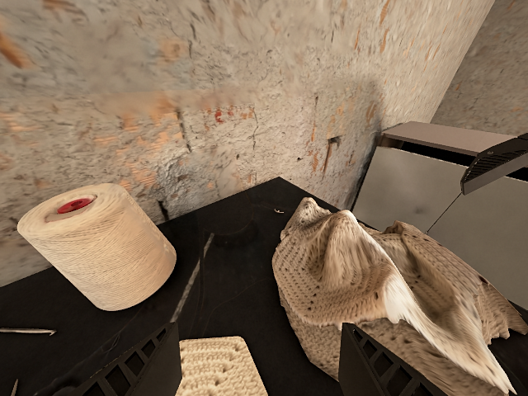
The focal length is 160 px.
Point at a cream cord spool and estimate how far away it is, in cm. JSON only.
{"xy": [80, 240], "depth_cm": 17.8}
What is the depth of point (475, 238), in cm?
76.8
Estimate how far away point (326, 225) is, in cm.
28.4
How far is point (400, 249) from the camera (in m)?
0.268
